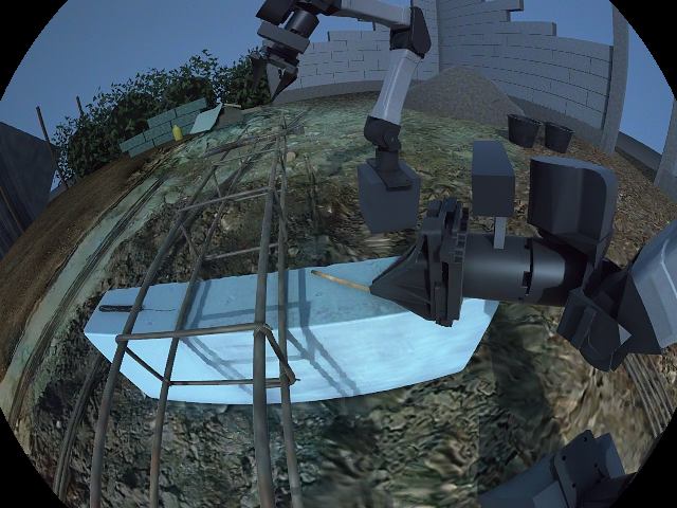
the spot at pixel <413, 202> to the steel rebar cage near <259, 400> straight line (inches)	25.2
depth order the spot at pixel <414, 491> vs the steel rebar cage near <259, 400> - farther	spot at pixel <414, 491>
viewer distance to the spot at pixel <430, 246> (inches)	7.1
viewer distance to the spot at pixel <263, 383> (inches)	5.2
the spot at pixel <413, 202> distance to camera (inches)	26.4
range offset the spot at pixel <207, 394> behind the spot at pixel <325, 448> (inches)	2.0
